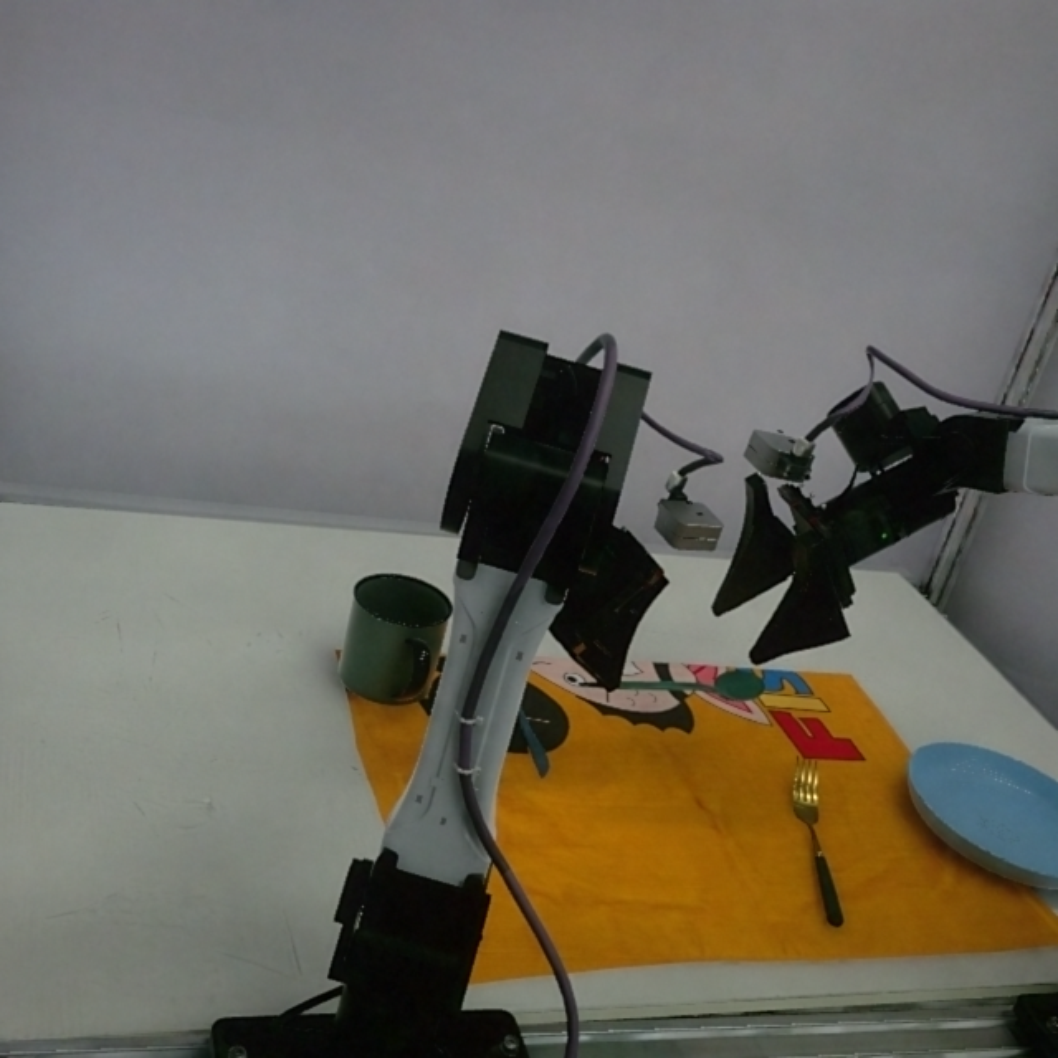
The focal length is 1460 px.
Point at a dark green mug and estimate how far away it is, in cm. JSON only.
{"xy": [412, 609], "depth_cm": 134.9}
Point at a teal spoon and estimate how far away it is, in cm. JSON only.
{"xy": [748, 683], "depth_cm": 129.2}
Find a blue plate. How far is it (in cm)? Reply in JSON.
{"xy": [1014, 829], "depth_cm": 137.4}
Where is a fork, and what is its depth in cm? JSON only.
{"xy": [830, 898], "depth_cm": 119.0}
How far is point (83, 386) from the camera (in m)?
1.477
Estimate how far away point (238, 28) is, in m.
1.356
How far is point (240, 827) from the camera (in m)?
1.108
